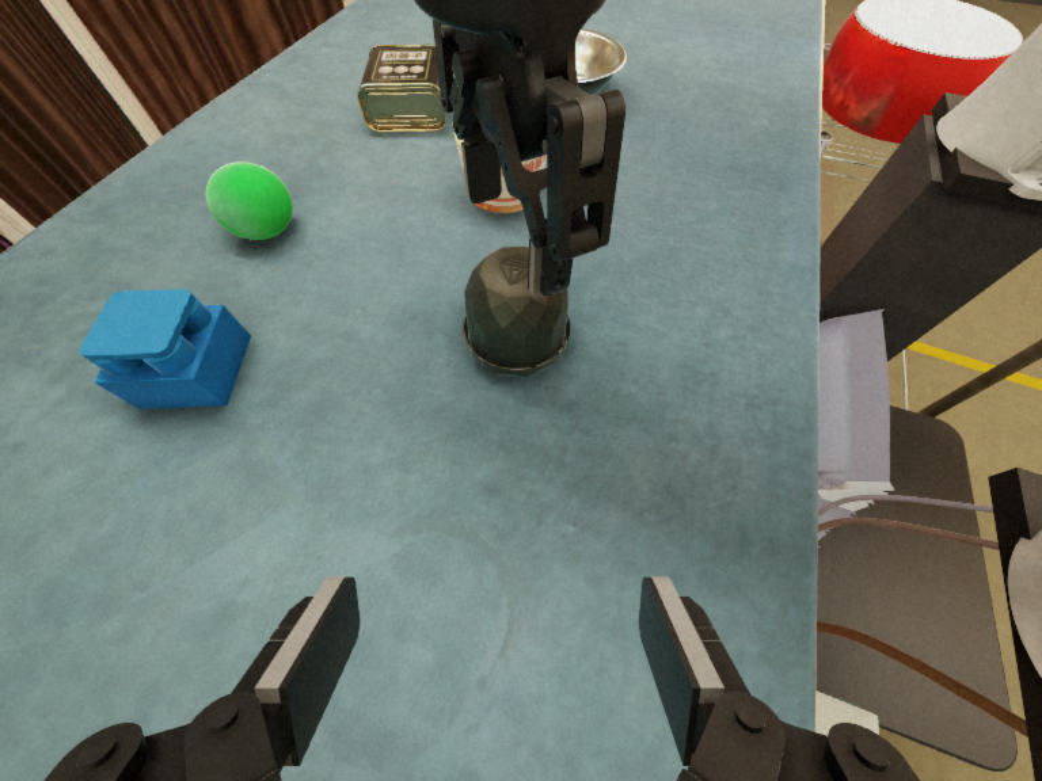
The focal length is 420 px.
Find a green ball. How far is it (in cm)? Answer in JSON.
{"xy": [238, 198], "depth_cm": 34.6}
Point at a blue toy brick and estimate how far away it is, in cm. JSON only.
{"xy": [179, 349], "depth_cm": 26.8}
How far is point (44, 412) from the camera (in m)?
0.302
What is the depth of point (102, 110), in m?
0.818
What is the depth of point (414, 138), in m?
0.476
